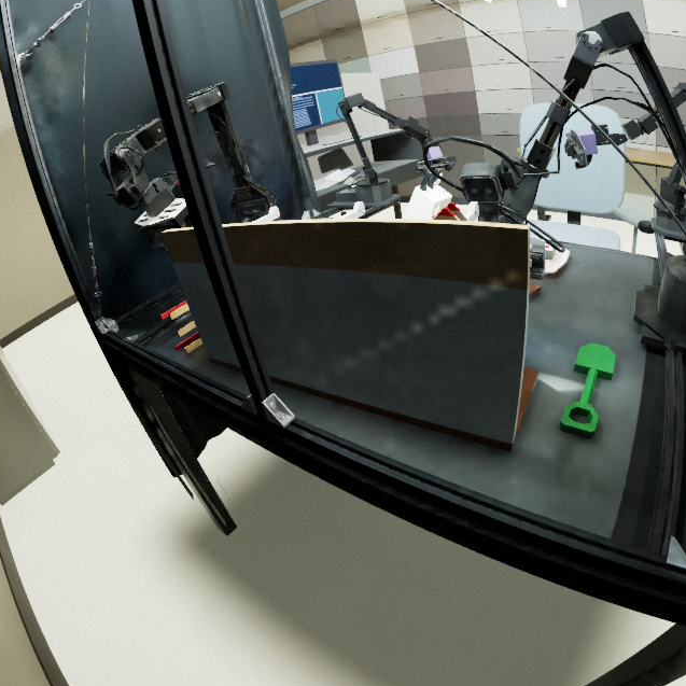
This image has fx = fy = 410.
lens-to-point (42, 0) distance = 48 centimetres
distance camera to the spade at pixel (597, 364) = 44 centimetres
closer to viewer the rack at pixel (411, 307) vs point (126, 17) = the rack at pixel (411, 307)
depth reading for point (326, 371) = 47 centimetres
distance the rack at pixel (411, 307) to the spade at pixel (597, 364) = 28 centimetres
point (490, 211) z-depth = 47 centimetres
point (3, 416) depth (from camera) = 134 centimetres
